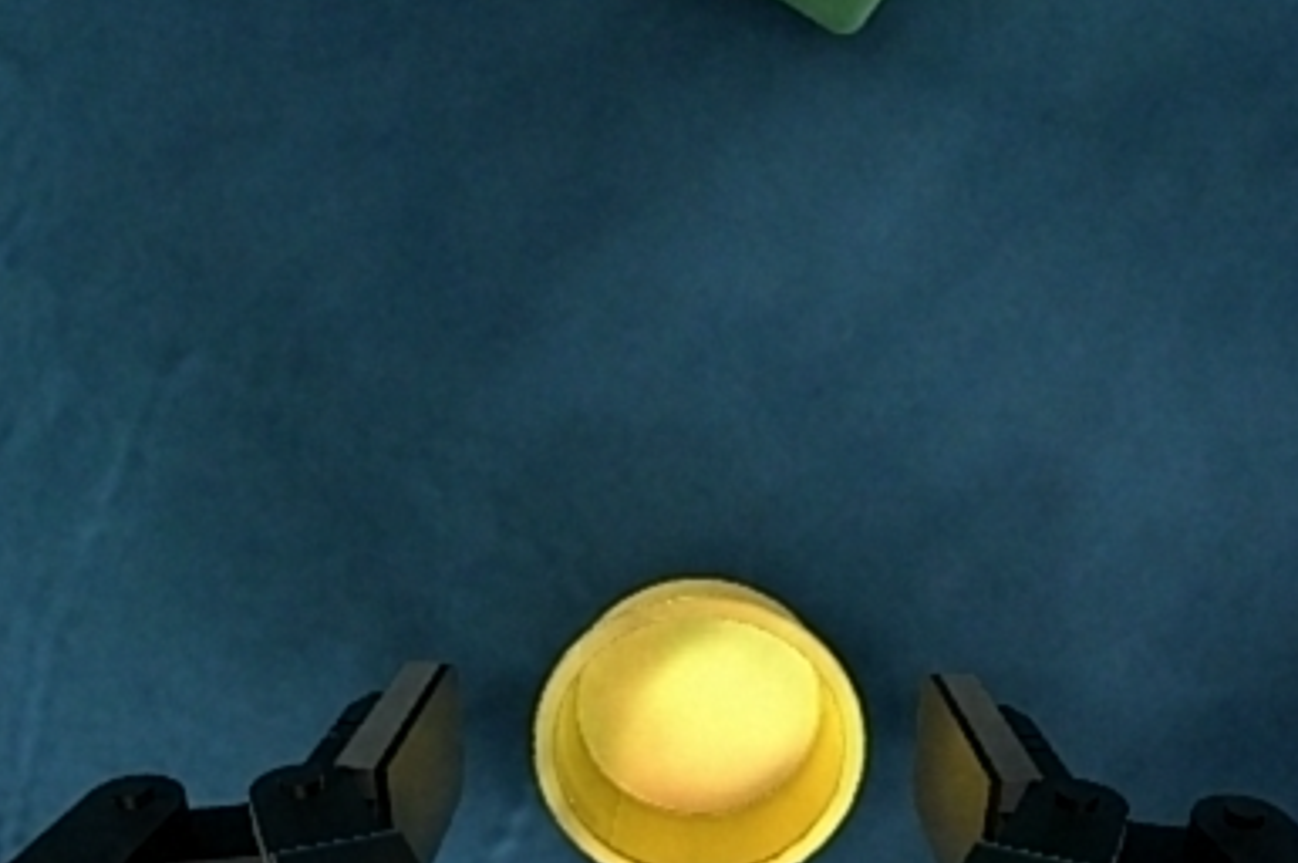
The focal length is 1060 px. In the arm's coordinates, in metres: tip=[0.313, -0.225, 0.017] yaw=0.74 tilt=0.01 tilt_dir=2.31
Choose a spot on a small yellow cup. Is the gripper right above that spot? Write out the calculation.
Small yellow cup: at (716, 783)
Going straight down, the gripper lands at: (690, 702)
Error right in the image ≈ 0.004 m
Error up in the image ≈ -0.015 m
Image right, in the arm's axes = (cos(yaw), sin(yaw)) = (cos(0.74), sin(0.74)) = (0.738, 0.674)
Image up, in the arm's axes = (-sin(yaw), cos(yaw)) = (-0.674, 0.738)
Move = error right × image right + error up × image up = 0.004 × (0.738, 0.674) + (-0.015) × (-0.674, 0.738) = (0.013, -0.008) m
Goal = tip + move = (0.313, -0.225) + (0.013, -0.008) = (0.326, -0.233) m
Length of the move = √(0.013² + (-0.008)²) = 0.015 m
Lined up (within 0.02 m)? 0.015 < 0.02, so yes
